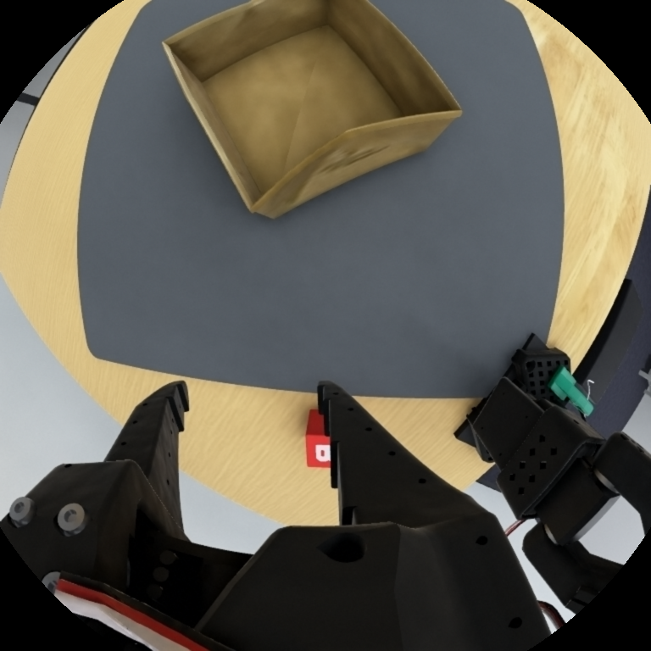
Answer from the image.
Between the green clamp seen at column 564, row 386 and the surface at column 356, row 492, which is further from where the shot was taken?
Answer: The green clamp seen at column 564, row 386 is further away.
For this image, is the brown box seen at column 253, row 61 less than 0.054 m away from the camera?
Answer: no
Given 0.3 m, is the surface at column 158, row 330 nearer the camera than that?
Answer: yes
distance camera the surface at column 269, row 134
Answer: Roughly 0.127 m from the viewpoint.
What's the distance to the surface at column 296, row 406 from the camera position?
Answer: About 0.179 m.
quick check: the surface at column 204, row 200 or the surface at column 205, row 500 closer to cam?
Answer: The surface at column 204, row 200 is nearer.
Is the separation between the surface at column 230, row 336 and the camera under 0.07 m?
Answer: no
